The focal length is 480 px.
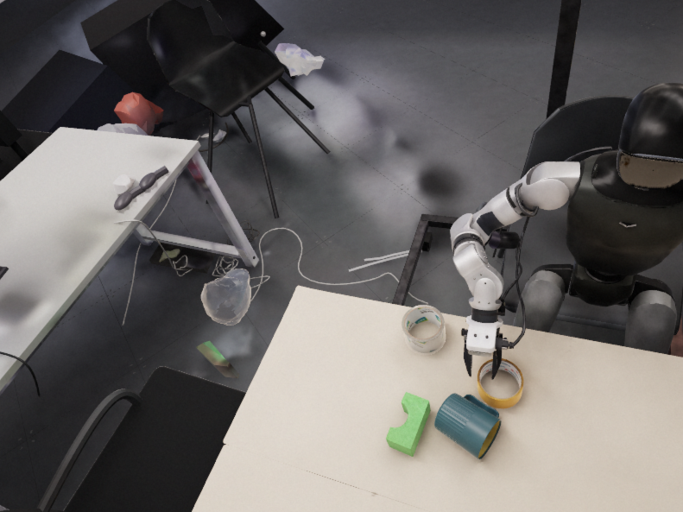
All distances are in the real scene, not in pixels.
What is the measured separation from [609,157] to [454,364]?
1.638 feet

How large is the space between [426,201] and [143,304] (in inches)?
57.86

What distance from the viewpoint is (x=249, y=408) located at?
3.456 feet

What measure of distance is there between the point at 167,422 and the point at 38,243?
0.772 meters

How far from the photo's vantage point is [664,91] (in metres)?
0.666

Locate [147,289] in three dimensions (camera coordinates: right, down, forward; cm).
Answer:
(-96.0, 16.7, 243.6)

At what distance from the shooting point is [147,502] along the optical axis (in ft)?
4.187

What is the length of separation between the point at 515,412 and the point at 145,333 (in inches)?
71.68

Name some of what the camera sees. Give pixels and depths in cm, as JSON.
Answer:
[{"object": "clear tape roll", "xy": [425, 313], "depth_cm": 106.5}, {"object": "green block", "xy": [407, 441], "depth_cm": 89.0}, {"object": "yellow tape roll", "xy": [492, 401], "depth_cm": 92.0}]

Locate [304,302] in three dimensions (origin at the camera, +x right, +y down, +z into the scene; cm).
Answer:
(-9.0, 11.5, 119.7)

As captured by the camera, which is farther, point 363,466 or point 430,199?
point 430,199

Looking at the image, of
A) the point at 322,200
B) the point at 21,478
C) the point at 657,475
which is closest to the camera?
the point at 657,475

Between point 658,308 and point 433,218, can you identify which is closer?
point 658,308

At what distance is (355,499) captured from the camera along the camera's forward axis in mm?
894

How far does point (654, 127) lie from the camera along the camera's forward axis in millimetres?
654

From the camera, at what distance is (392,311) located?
3.700 ft

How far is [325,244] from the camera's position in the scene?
2.369 m

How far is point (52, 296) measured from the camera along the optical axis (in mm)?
1481
